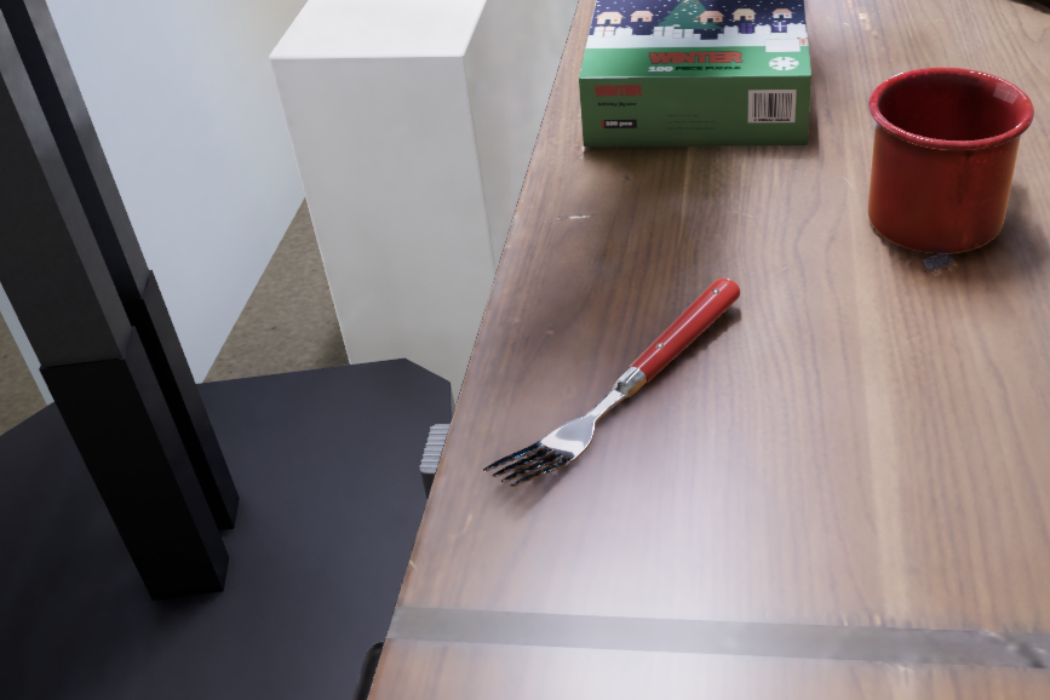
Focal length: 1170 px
Prompt: Could you figure out which of the red cup and the fork is farther away? Reply in plain English.
Response: the red cup

Prompt: How wide does the hand have to open to take the red cup? Use mm. Reply in plain English.
Response: 80 millimeters

Prompt: how long the red cup in real life
Use mm. Reply in plain English.
Response: About 114 millimeters.

